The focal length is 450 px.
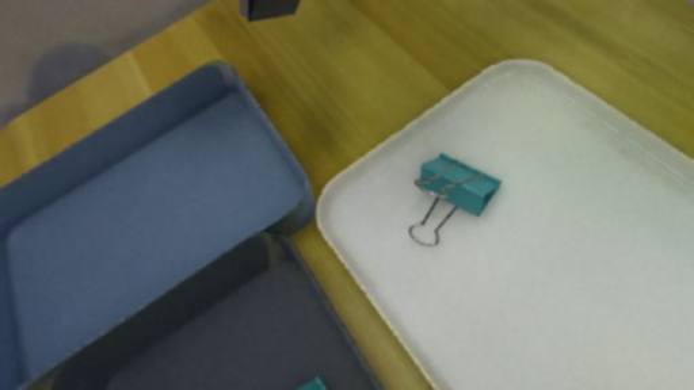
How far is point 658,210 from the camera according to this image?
290mm

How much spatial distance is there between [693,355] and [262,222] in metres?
0.289

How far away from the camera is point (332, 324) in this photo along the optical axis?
1.001 feet

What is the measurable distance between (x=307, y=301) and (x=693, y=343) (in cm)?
23.1

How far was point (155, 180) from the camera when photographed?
15.99 inches

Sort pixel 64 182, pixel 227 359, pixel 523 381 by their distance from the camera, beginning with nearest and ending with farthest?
pixel 523 381
pixel 227 359
pixel 64 182

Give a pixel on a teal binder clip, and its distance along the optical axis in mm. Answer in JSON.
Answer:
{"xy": [464, 186], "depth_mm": 306}

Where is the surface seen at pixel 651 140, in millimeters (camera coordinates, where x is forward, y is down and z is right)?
(305, -37, 206)

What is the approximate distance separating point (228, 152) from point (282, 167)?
58 millimetres

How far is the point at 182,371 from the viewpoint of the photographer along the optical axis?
314 millimetres

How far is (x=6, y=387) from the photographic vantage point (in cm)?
32.5

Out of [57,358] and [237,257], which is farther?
[57,358]

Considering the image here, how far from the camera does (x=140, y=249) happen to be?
14.69 inches

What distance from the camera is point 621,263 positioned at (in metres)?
0.280

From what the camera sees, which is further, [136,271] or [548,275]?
[136,271]

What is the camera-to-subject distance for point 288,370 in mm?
297

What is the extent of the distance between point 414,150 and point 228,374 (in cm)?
21.2

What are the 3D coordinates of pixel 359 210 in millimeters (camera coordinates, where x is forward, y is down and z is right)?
(342, 12, 10)
